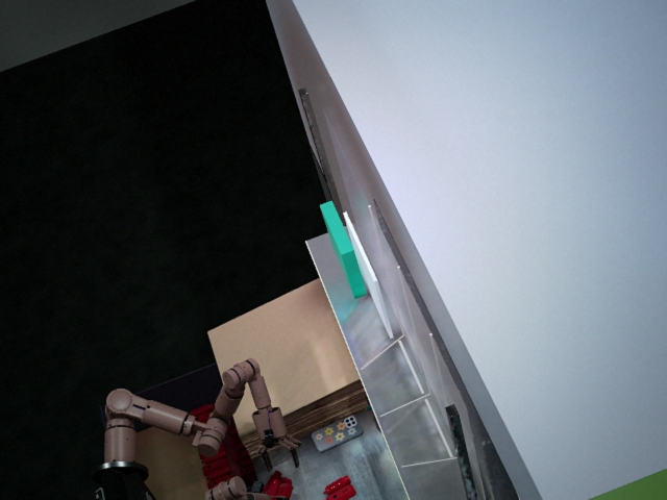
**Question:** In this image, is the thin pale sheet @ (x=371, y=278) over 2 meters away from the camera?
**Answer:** Yep.

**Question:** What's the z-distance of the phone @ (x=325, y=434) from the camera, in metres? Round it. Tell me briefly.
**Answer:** Approximately 3.6 meters.

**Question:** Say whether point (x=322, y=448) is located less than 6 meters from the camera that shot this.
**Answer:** Yep.

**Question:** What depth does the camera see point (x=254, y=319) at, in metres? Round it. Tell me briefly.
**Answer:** I'd estimate 3.8 meters.

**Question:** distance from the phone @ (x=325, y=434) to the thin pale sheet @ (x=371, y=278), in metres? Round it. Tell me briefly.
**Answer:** I'd say 0.7 meters.

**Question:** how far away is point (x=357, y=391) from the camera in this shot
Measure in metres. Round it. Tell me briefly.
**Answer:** About 3.6 meters from the camera.

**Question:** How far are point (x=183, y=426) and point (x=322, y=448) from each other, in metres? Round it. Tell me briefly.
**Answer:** Roughly 0.5 meters.

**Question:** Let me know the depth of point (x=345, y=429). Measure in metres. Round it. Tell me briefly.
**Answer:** Approximately 3.6 meters.

